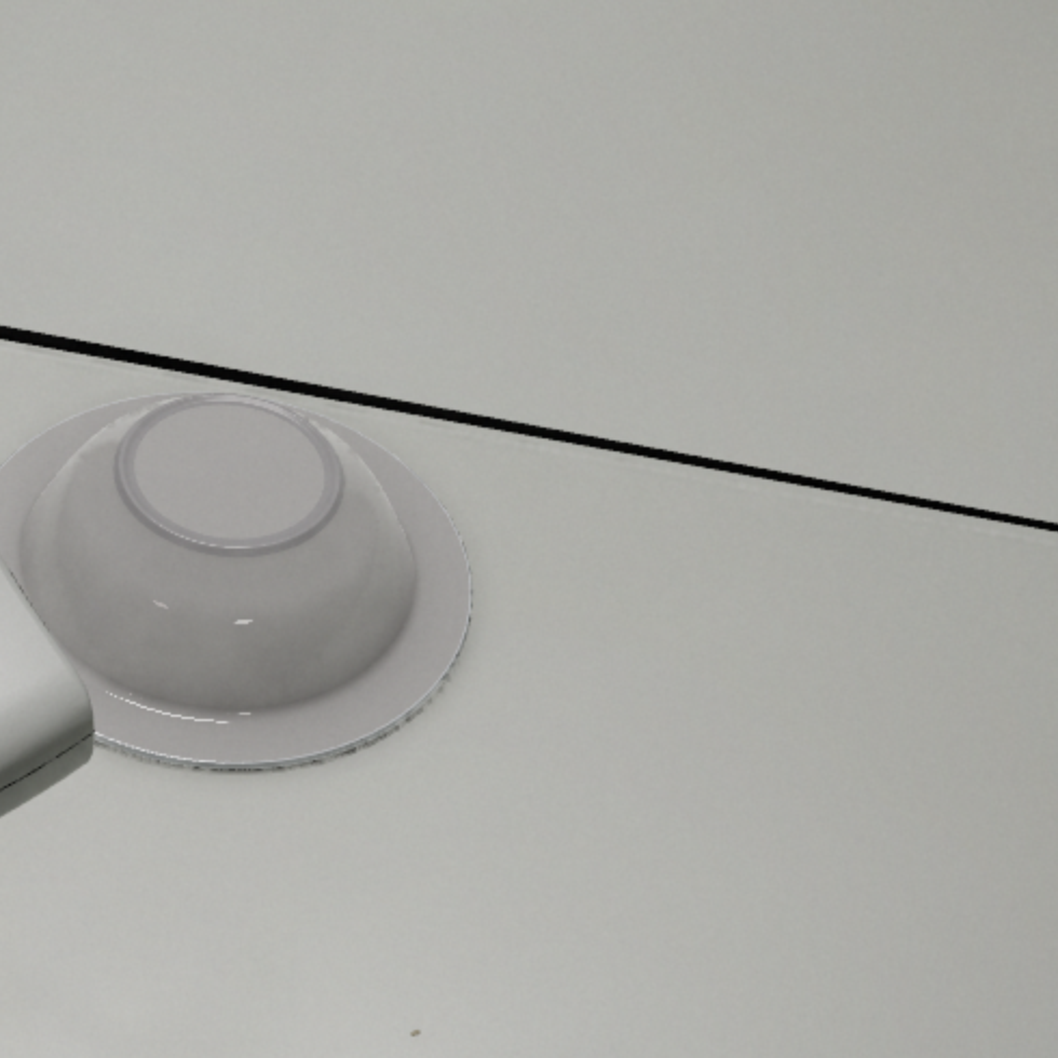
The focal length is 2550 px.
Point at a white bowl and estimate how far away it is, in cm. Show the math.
Location: (264, 640)
Endpoints: (152, 395), (337, 753)
Apparent size = √((337 − 152)² + (753 − 395)²) = 403 px
True size ≈ 13.0 cm
Depth = focal length × true size ÷ apparent size = 2550 × 13.0 ÷ 403 = 82.3 cm
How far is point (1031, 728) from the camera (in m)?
0.821
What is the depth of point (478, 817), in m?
0.776
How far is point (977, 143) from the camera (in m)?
1.023
